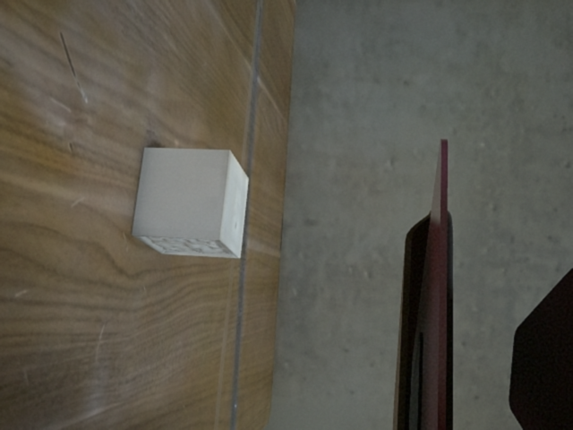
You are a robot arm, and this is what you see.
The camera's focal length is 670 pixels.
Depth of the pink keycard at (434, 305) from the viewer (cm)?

7.7 cm

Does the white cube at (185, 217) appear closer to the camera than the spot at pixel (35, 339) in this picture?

no

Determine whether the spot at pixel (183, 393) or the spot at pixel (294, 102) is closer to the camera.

the spot at pixel (183, 393)

